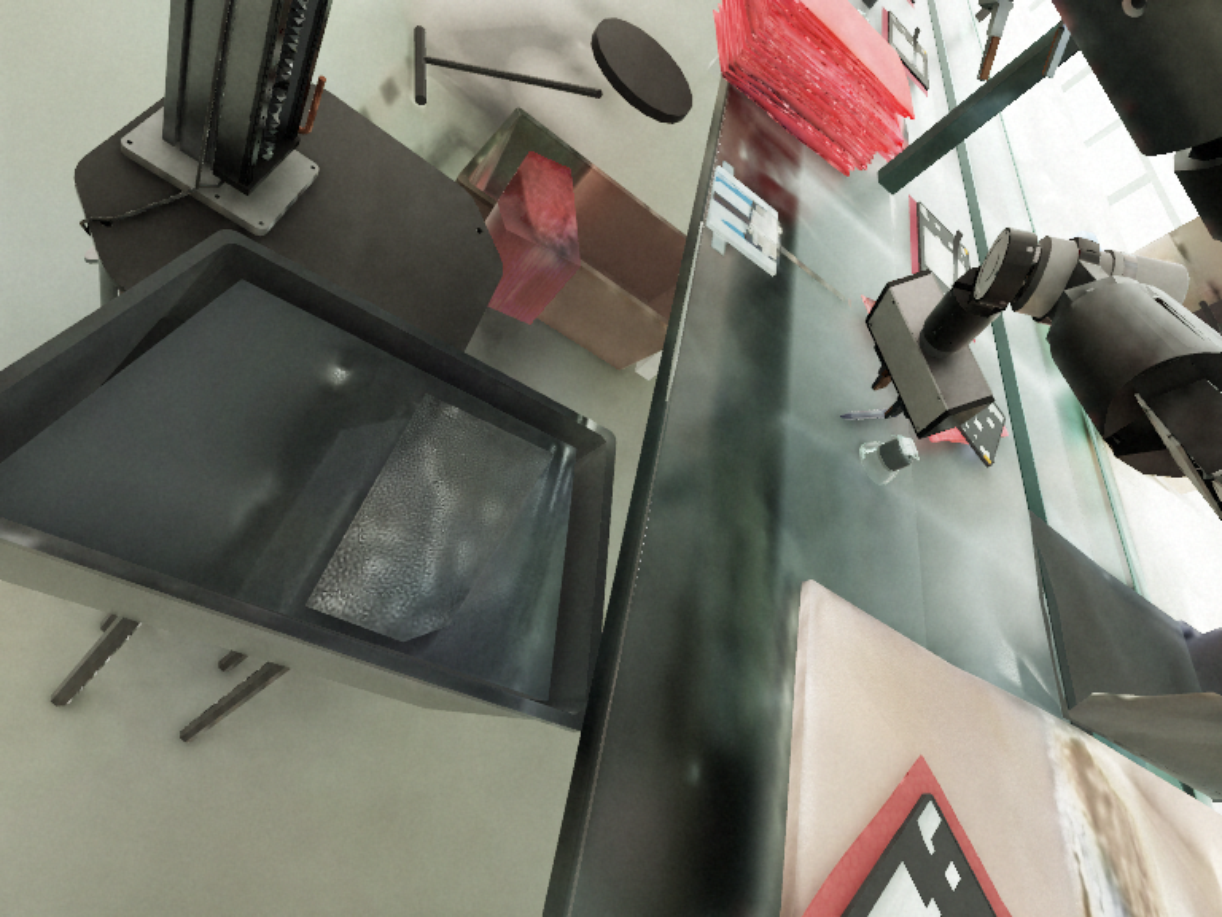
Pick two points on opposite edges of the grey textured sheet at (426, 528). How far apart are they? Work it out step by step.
Actual size ≈ 11.9 cm
Edge pixels: (367, 494), (486, 562)
Size in pixels = sqrt((486 - 367)^2 + (562 - 494)^2) = 137 px
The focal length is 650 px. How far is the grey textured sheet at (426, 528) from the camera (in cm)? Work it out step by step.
Distance = focal length * actual size / size in pixels = 650 * 11.9 / 137 = 56.5 cm
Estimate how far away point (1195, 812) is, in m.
0.857
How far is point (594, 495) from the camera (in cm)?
69.6
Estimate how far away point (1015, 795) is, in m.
0.654
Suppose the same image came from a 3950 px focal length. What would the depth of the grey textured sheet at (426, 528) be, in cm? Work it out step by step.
Distance = focal length * actual size / size in pixels = 3950 * 11.9 / 137 = 343.1 cm
